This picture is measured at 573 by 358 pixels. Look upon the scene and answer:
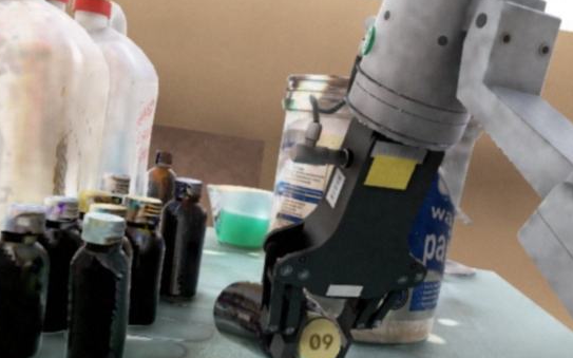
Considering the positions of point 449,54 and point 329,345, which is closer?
point 449,54

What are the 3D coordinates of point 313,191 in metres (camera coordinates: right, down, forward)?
(0.025, 0.012, 0.549)

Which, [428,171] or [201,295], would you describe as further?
[201,295]

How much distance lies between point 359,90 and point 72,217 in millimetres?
293

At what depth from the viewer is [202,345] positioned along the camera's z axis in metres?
0.489

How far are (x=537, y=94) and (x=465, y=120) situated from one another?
0.041 meters

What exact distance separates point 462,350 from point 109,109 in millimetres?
510

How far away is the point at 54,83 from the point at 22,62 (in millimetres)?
32

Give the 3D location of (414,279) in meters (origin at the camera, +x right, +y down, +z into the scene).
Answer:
(0.070, 0.055, 0.324)

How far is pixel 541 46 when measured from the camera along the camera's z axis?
0.223m

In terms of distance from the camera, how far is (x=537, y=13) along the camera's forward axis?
0.219 meters

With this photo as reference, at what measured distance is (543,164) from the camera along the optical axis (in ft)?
0.614

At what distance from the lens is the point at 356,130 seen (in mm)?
284

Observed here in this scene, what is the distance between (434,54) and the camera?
24.4 centimetres

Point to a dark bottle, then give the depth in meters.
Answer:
[103, 331], 0.403 meters

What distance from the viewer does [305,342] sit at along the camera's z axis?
0.332m

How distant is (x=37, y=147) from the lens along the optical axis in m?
0.556

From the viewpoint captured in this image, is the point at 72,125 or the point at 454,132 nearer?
the point at 454,132
